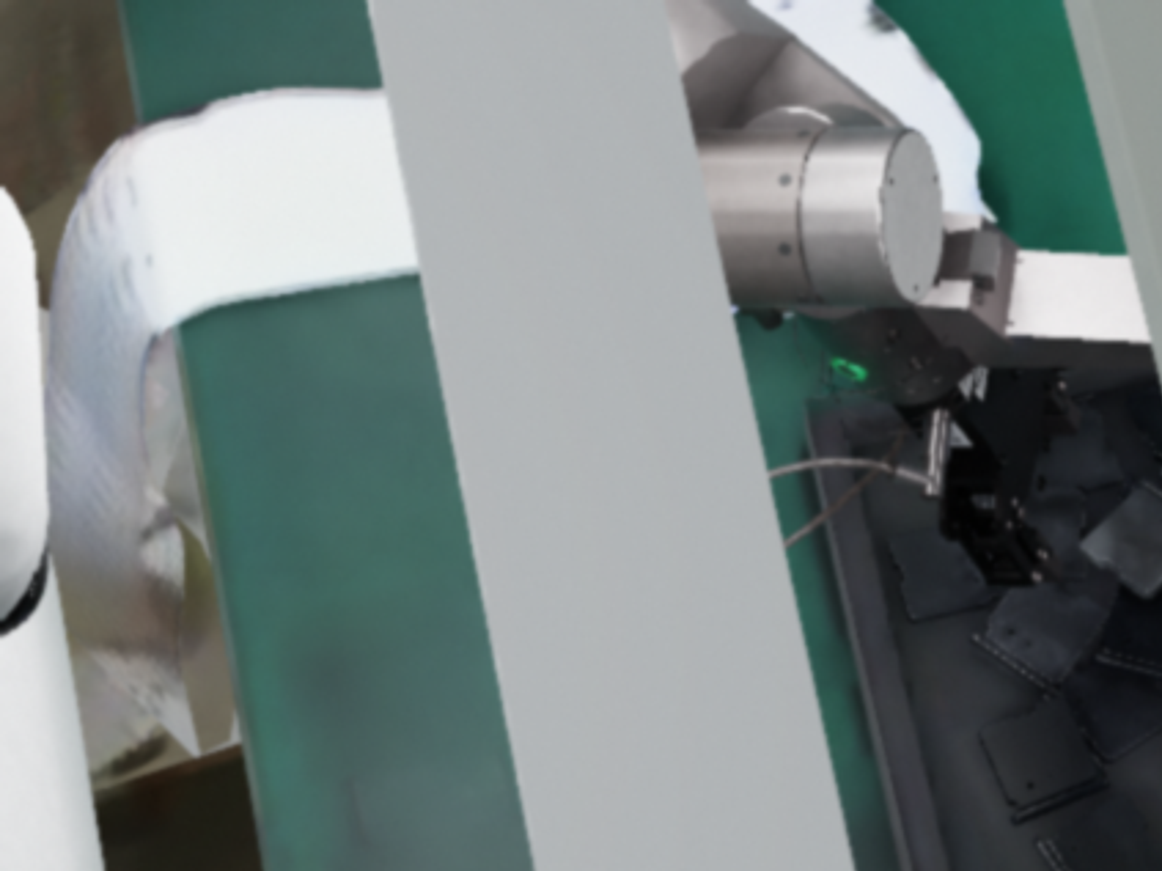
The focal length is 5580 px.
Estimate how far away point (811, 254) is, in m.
1.862
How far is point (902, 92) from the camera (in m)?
2.251
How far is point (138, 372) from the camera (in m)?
2.288
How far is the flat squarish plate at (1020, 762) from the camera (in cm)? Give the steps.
True span ≈ 4.0 cm
Opposite edges: (1024, 714), (1062, 807)
Span in the image = √((1062 - 1024)² + (807 - 714)²) = 100 px
Depth = focal length × true span / span in the image = 5580 × 4.0 / 100 = 223.2 cm
